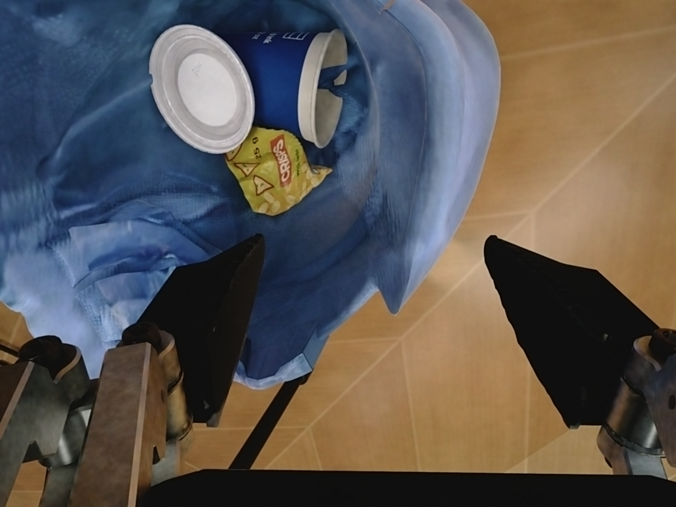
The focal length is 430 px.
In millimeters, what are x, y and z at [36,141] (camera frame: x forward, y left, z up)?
(250, 174, 65)

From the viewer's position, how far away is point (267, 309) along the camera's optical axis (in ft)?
0.851

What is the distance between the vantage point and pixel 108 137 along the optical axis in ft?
0.975

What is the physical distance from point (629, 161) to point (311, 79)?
0.287 m

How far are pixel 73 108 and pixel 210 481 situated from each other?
0.290m

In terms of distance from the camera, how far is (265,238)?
0.336 metres

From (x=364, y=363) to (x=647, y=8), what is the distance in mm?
424

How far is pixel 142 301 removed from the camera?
9.96 inches

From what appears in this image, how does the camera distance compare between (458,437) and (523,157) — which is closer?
(523,157)

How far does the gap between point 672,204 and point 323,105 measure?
12.85 inches

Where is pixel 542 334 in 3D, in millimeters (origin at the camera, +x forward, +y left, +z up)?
(94, -44, -18)

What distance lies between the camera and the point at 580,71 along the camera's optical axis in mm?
352

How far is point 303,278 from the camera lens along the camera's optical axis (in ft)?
0.894

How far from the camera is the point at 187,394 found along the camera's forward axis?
0.080m

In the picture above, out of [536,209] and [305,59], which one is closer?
[305,59]

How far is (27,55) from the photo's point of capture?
22.5cm

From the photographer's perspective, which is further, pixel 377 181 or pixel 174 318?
pixel 377 181
